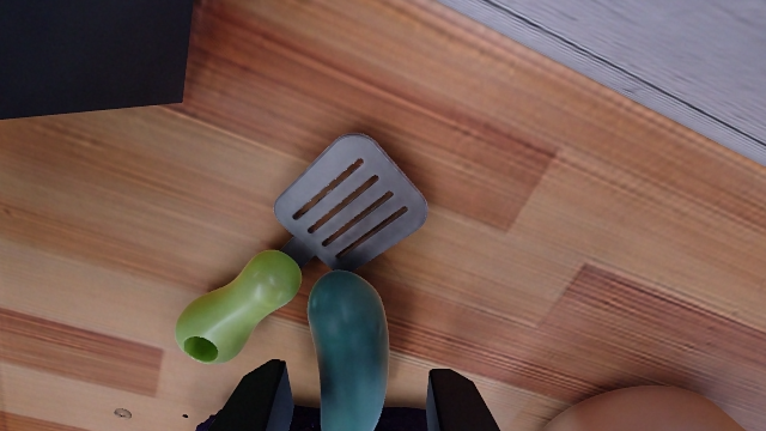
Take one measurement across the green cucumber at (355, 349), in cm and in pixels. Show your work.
True span ≈ 2.2 cm
Endpoints: (316, 354), (388, 346)
Span in the image = √((388 − 316)² + (354 − 346)²) = 72 px
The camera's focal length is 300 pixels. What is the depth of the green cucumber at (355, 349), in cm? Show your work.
Distance = focal length × true span / span in the image = 300 × 2.2 / 72 = 9.2 cm
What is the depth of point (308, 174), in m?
0.083
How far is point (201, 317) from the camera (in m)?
0.088
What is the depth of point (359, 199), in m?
0.085
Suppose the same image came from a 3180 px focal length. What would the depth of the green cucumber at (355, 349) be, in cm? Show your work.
Distance = focal length × true span / span in the image = 3180 × 2.2 / 72 = 97.2 cm
